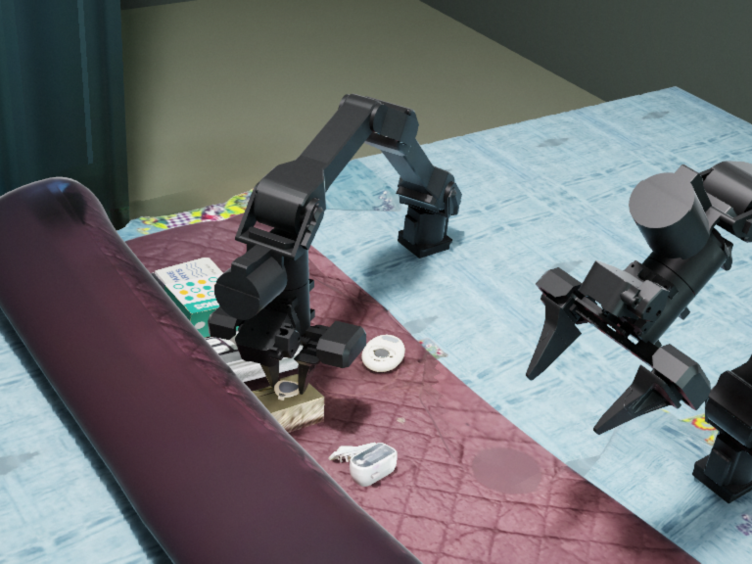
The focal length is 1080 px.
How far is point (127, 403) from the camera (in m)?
1.194
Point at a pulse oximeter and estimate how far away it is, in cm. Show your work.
Position in the image: (377, 464)
Edges: (351, 476), (396, 450)
Size in the image = √((396 - 351)² + (476 - 450)²) = 52 px
Real size ≈ 6.2 cm
Distance from the camera = focal length · real size / size in the image = 1080 · 6.2 / 52 = 128.8 cm
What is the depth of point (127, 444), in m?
1.158
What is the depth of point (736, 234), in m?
0.960
